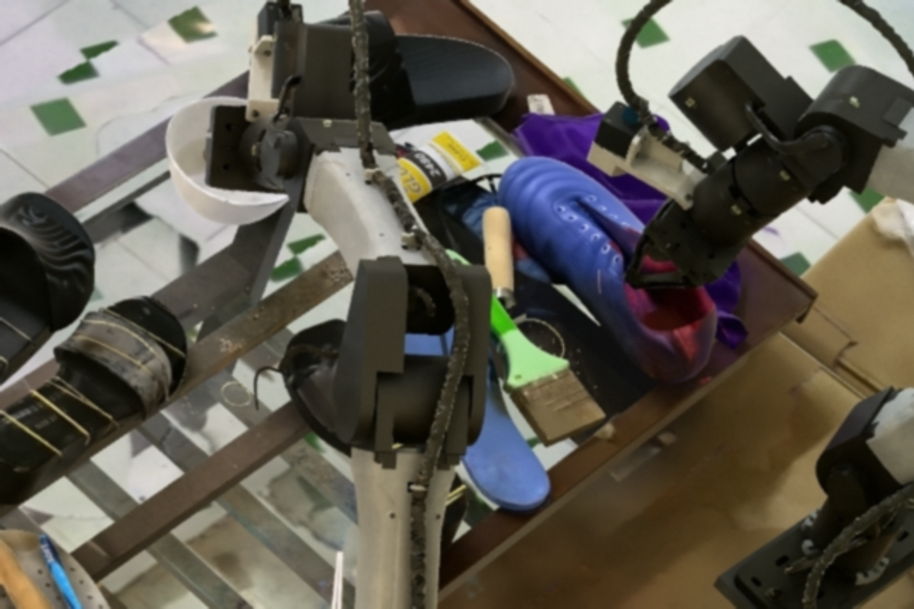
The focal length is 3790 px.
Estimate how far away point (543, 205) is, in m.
3.14
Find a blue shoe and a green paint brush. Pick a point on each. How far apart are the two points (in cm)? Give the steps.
Blue shoe: at (605, 240), depth: about 309.9 cm
Green paint brush: at (535, 379), depth: about 304.3 cm
Gap across the image: about 12.7 cm
Depth gap = 309.9 - 304.3 = 5.6 cm
Distance = sqrt(gap across the image^2 + depth gap^2) = sqrt(12.7^2 + 5.6^2) = 13.9 cm
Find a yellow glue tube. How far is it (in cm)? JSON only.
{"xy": [440, 150], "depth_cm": 316.9}
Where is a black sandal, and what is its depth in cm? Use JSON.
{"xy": [122, 365], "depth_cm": 289.4}
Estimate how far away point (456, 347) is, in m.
2.57
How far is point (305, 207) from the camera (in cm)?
274.8
